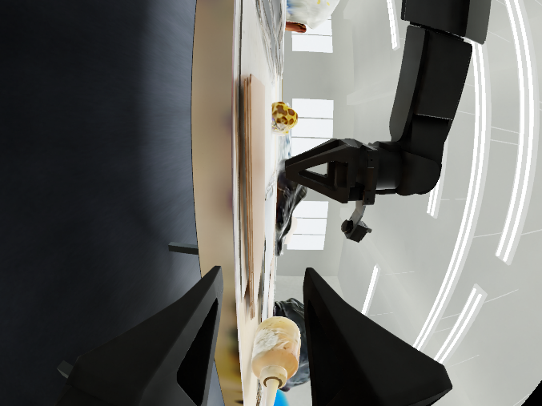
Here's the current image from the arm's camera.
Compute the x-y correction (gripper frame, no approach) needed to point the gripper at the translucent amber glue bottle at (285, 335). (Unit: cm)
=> 3 to the right, then 20 down
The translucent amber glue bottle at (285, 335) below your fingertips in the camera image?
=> yes
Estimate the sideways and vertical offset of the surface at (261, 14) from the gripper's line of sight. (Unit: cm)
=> 0 to the left, then 15 up
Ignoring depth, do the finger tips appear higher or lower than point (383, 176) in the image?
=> lower
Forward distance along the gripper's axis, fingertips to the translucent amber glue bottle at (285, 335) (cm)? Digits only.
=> 9
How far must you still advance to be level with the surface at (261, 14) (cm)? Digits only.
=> 16
